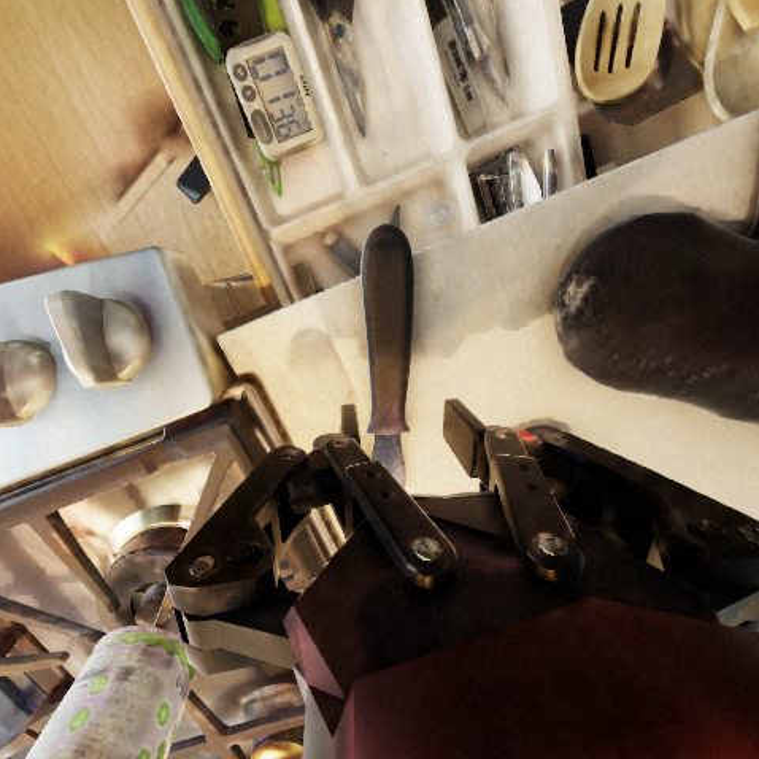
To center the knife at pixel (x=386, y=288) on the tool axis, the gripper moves 0.1 cm left and 6.3 cm up.
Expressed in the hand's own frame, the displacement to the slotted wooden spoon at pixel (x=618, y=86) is 19.4 cm right, 21.3 cm up and 16.0 cm forward.
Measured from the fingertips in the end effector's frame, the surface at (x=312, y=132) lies 5.1 cm left, 19.5 cm up and 20.4 cm forward.
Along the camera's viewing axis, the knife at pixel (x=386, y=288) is 19.6 cm out.
